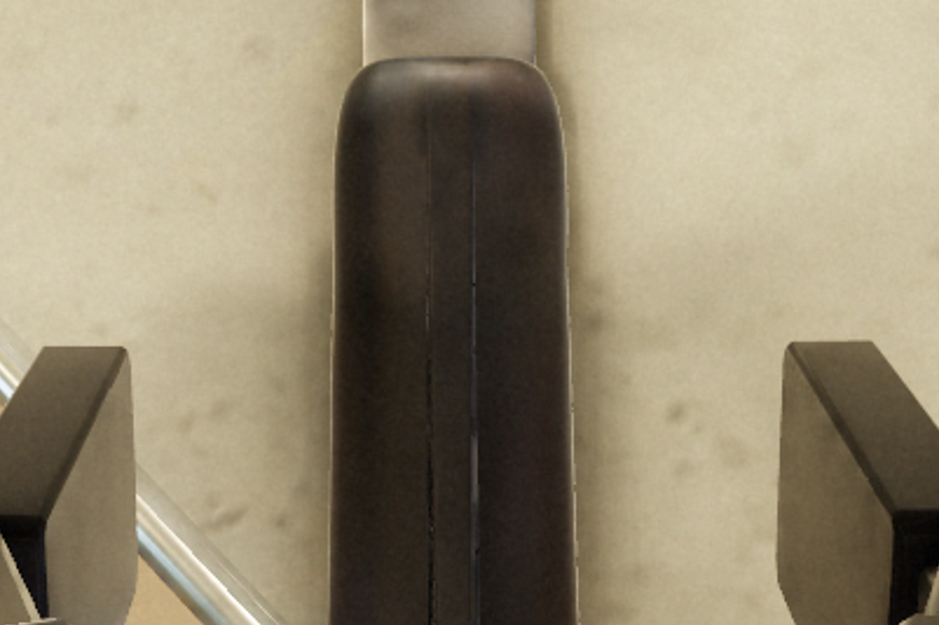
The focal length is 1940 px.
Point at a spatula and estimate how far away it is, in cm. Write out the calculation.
Location: (455, 263)
Edges: (333, 156), (566, 156)
Apparent span = 566 - 333 = 233 px
Physical span ≈ 2.7 cm
Depth = focal length · physical span / apparent span = 1940 · 2.7 / 233 = 22.5 cm
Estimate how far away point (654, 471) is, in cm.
23.2
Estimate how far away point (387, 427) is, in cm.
21.6
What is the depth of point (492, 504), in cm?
21.4
